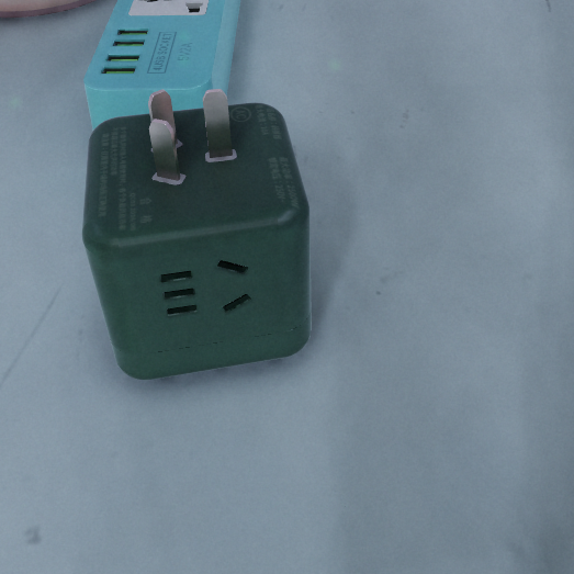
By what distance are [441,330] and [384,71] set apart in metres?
0.16

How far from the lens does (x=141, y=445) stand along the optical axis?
21.3cm

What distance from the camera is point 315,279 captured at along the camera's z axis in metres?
0.25

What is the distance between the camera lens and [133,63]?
29.3cm

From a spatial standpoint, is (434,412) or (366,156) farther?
(366,156)

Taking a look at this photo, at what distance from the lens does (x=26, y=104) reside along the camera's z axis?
33.0cm

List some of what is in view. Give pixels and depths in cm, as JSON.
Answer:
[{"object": "dark green cube plug adapter", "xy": [212, 202], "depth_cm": 19.1}]

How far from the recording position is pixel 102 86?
0.925 feet

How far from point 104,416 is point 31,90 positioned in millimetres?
183

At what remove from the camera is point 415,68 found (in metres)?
0.34

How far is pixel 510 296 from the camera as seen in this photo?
0.24m

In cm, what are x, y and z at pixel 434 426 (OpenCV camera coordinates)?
(4.1, 3.7, 21.3)

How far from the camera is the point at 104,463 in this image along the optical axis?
0.21 meters

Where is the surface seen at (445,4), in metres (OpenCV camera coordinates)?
(0.086, -0.153, 0.388)

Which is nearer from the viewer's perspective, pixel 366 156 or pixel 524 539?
pixel 524 539

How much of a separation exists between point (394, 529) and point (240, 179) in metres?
0.10

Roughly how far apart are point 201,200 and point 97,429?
7.2 centimetres
